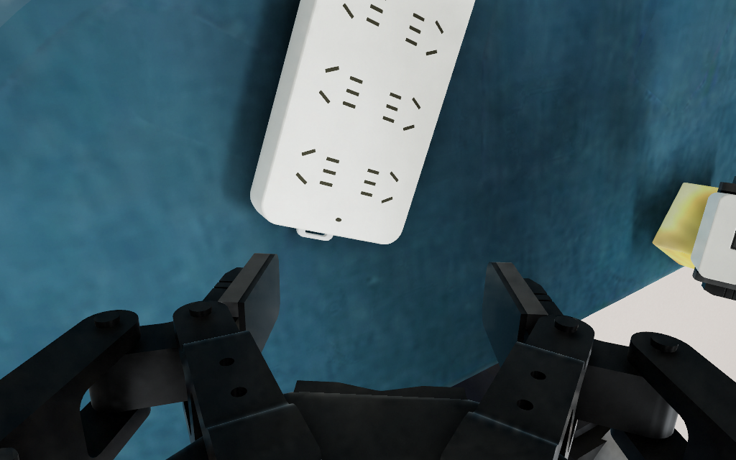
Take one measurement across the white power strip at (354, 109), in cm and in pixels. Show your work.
True span ≈ 9.3 cm
Edge pixels: (276, 89), (434, 130)
Span in pixels = sqrt((434 - 276)^2 + (130 - 89)^2) = 163 px
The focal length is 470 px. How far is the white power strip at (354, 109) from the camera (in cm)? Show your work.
Depth = focal length * true span / span in pixels = 470 * 9.3 / 163 = 26.8 cm
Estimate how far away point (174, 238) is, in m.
0.253
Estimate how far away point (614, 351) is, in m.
0.106
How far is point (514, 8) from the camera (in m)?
0.318
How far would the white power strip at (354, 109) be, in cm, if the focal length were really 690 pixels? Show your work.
Depth = focal length * true span / span in pixels = 690 * 9.3 / 163 = 39.4 cm
